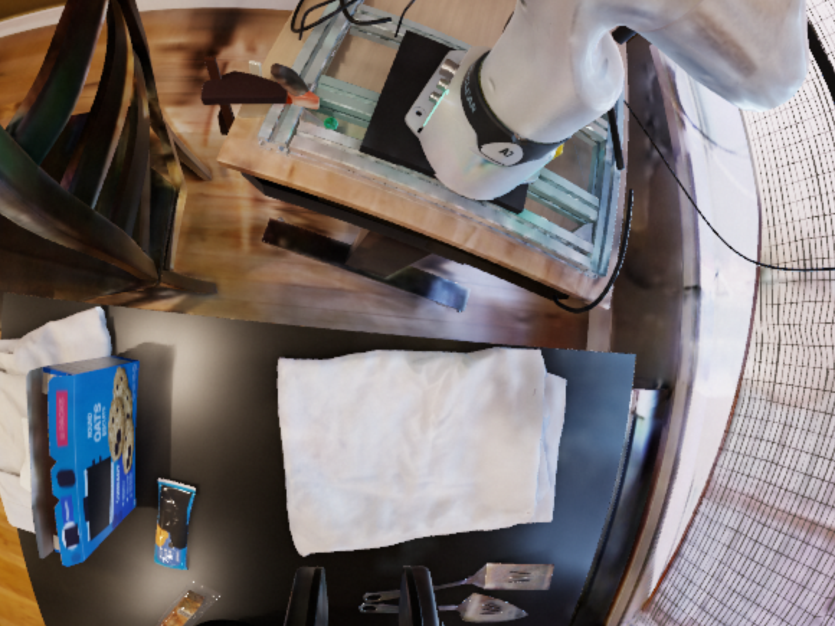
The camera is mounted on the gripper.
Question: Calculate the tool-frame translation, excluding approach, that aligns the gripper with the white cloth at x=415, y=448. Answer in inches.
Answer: 2.4 right; 5.4 down

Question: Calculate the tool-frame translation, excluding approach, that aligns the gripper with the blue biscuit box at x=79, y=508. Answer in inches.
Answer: 10.6 left; 5.3 down

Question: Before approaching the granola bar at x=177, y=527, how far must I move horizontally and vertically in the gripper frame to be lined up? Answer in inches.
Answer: 9.2 left; 9.2 down

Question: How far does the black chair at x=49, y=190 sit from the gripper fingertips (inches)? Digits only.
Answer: 14.8

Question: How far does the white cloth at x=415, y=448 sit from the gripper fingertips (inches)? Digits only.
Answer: 15.4

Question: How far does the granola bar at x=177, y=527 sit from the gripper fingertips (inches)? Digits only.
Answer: 17.5

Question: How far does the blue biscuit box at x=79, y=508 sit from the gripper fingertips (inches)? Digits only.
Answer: 13.7

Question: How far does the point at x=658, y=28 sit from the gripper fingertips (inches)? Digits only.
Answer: 11.6

